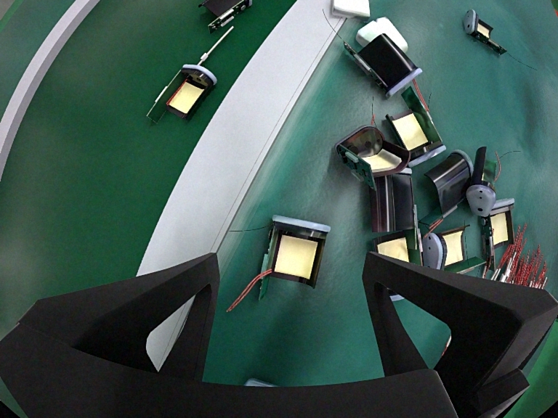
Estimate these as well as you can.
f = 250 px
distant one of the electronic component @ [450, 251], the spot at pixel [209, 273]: The electronic component @ [450, 251]
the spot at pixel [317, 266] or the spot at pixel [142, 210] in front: The spot at pixel [317, 266]
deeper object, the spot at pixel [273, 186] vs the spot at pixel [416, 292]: The spot at pixel [273, 186]
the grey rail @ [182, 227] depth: 165 mm
